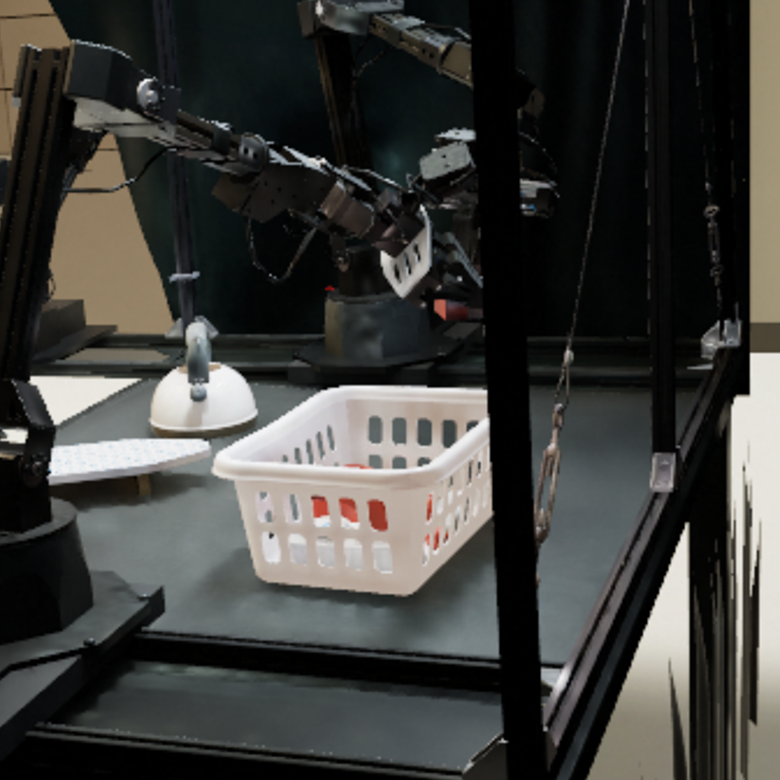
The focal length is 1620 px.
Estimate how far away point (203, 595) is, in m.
1.35
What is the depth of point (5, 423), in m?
1.18
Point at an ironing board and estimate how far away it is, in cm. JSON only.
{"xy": [75, 458], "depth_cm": 165.7}
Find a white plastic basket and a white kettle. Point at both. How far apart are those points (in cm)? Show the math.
White plastic basket: at (405, 500), depth ≈ 127.9 cm
White kettle: at (196, 412), depth ≈ 182.1 cm
Difference across the image ≈ 21.0 cm
Depth difference = 182.1 − 127.9 = 54.2 cm
Distance = √(difference across the image² + depth difference²) = √(21.0² + 54.2²) = 58.1 cm
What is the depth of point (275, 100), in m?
2.19
